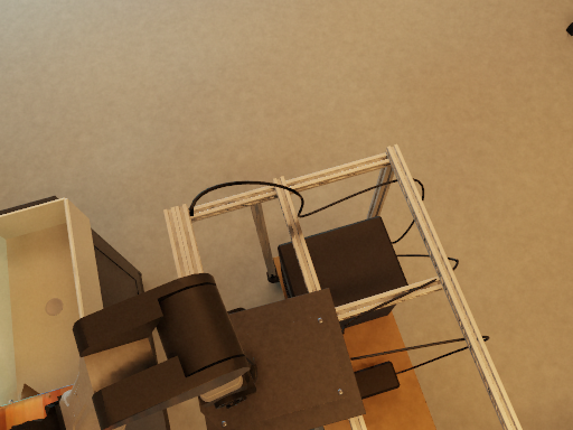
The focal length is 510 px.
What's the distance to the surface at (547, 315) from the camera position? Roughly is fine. 1.4m
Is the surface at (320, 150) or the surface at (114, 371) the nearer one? the surface at (114, 371)
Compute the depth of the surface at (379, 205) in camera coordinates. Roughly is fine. 1.1m
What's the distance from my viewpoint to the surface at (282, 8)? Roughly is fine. 1.8m
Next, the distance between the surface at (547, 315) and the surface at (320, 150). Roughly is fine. 0.8m
